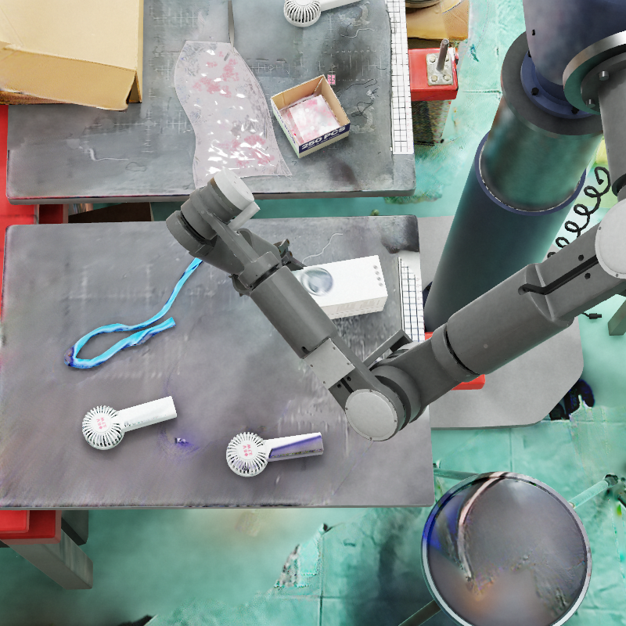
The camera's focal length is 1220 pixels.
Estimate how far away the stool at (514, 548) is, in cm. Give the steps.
Real span: about 29.5 cm
Endpoints: (420, 544), (591, 553)
Apparent span = sqrt((591 - 420)^2 + (553 - 544)^2) = 171 px
Distance from the camera = focal length * real span / apparent span = 1220 * 29.5 / 171 = 210.5 cm
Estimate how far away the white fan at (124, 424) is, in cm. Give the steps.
Real span: about 13.8 cm
Endpoints: (83, 430), (175, 417)
Apparent span = sqrt((175 - 83)^2 + (430 - 417)^2) = 93 px
Distance from the camera = focal length * real span / apparent span = 1220 * 13.8 / 93 = 181.0 cm
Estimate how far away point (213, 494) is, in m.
1.766
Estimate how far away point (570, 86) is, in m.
1.399
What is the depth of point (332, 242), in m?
1.888
